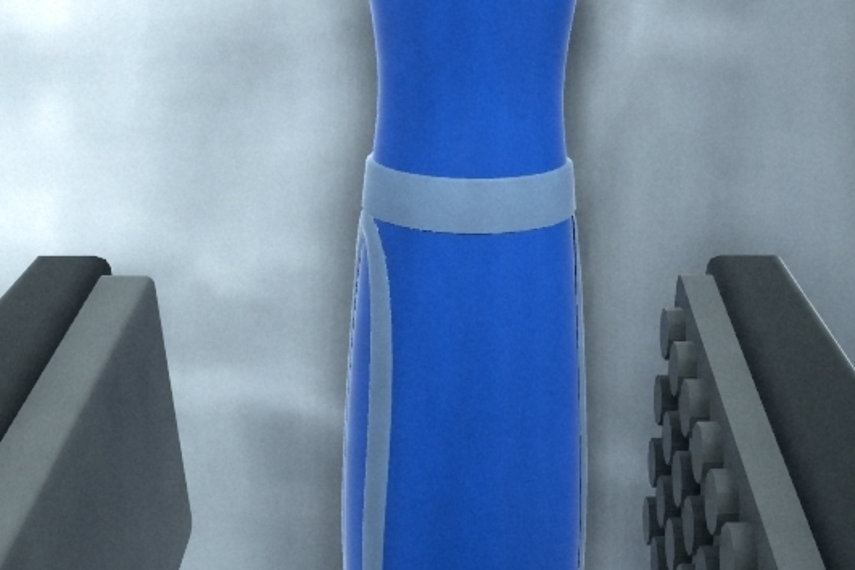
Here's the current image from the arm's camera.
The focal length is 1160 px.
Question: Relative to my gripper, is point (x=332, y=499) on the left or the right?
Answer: For point (x=332, y=499), it's left.

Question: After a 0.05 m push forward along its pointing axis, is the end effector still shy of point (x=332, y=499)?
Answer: No.

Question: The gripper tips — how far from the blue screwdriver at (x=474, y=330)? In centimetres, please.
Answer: I estimate 1.4 cm.

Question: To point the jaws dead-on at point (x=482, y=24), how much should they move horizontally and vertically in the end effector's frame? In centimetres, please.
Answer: Move 0.5 cm right and 2.0 cm up.

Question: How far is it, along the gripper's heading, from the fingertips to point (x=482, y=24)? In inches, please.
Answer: That'd be 0.7 in.

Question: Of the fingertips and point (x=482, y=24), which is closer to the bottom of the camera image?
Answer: The fingertips are closer to the bottom edge than point (x=482, y=24).

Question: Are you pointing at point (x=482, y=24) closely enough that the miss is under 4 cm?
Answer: Yes.

